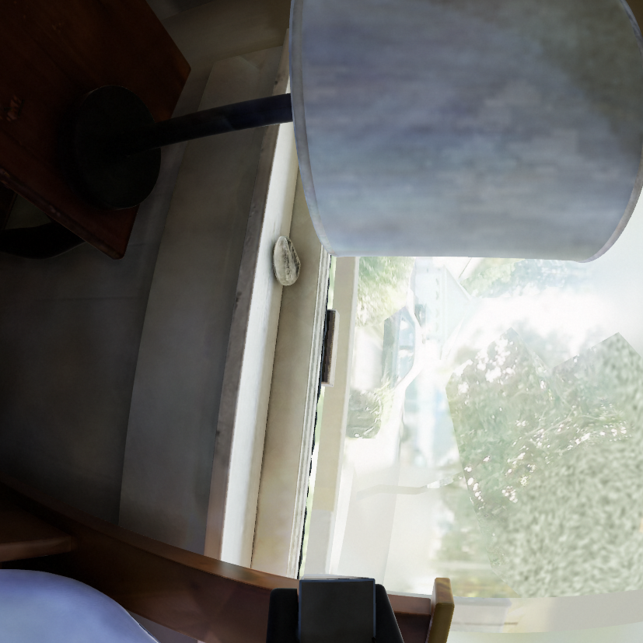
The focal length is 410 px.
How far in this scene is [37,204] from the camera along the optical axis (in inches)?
12.96

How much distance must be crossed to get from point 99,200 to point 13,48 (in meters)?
0.199

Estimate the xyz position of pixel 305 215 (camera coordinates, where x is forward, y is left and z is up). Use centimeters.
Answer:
(52.9, 2.1, 14.1)

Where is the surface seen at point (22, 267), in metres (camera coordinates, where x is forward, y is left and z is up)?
(0.618, 0.564, 0.106)

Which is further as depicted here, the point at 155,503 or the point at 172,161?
the point at 172,161

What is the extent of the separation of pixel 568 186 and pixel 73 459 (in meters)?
0.627

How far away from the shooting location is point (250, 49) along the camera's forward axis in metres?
0.615

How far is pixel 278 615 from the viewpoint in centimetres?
7.6

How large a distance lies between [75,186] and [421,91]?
1.177ft

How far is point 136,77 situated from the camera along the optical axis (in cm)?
44.0

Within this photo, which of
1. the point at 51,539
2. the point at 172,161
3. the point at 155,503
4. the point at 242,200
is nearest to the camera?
the point at 51,539

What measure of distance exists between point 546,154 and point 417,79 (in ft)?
0.276

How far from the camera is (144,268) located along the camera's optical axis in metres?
0.524

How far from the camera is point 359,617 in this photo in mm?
71

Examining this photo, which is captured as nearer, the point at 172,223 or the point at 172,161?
the point at 172,223

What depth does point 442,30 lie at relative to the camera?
176 millimetres

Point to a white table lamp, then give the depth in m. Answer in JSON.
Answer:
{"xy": [525, 117], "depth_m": 0.186}

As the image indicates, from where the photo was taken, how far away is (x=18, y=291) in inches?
23.75
